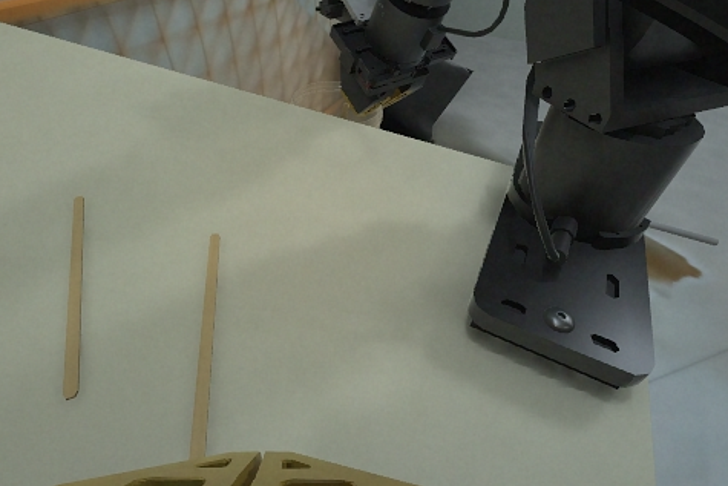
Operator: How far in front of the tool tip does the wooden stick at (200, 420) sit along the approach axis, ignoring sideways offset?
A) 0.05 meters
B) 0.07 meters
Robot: B
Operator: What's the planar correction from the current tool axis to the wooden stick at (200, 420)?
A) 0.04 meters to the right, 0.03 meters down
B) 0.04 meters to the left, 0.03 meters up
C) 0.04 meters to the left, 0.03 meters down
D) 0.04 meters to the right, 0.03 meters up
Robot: C
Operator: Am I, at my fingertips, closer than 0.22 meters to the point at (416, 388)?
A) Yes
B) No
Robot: A
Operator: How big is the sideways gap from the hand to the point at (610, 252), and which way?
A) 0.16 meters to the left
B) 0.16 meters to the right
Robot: B
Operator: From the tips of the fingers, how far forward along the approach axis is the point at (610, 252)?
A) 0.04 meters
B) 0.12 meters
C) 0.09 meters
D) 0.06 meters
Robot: B
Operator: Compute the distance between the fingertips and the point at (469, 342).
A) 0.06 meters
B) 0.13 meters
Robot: B
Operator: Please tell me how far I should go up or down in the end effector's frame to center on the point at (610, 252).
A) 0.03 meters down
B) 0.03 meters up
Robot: B
